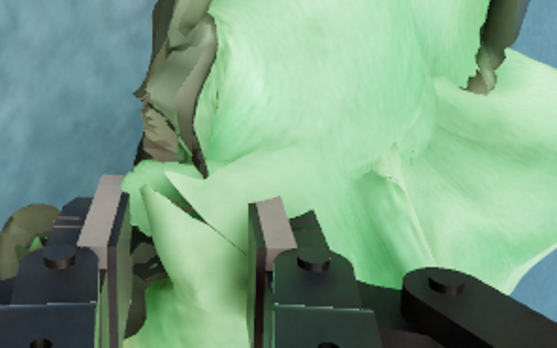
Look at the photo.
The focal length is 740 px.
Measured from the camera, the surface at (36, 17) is 22.1 cm away.
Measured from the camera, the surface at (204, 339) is 14.9 cm away.
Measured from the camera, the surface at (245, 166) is 14.4 cm away.
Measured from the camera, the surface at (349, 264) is 11.6 cm away.
